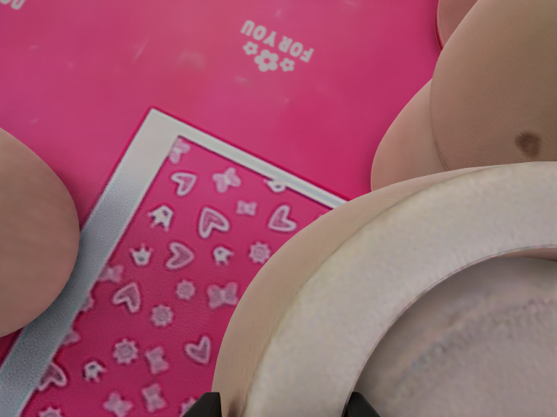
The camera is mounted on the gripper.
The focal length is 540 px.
Q: Can you estimate how far the surface at [379, 413] is from the surface at [147, 349]?
A: 11.6 inches
Q: What distance is the surface at [77, 79] from the camera at?
A: 16.6 inches
Q: How far away from the viewer does the surface at [403, 316] sit?
A: 4.6 inches
Q: Next: the surface at [147, 349] or the surface at [523, 216], which is closer to the camera?
A: The surface at [523, 216]
Q: From the camera's point of view, which is nearer: the surface at [223, 279] or the surface at [549, 259]?
A: The surface at [549, 259]
